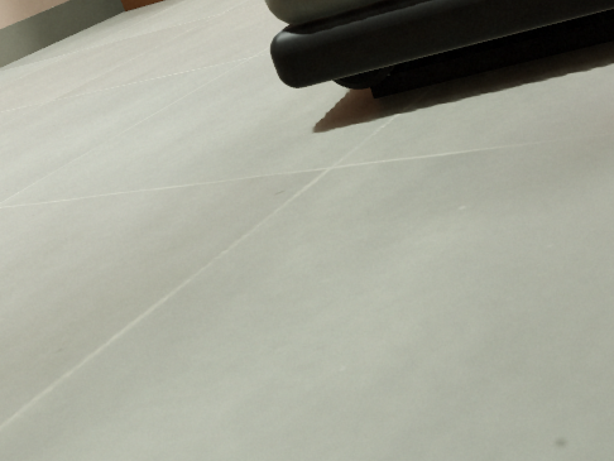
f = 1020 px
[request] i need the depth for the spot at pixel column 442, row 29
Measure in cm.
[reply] Approx. 106.4 cm
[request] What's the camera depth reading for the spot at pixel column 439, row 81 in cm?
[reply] Approx. 118.2 cm
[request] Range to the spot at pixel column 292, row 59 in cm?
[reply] Approx. 113.9 cm
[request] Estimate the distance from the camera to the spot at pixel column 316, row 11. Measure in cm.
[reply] Approx. 112.3 cm
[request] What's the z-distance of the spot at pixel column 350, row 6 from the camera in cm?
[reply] Approx. 111.3 cm
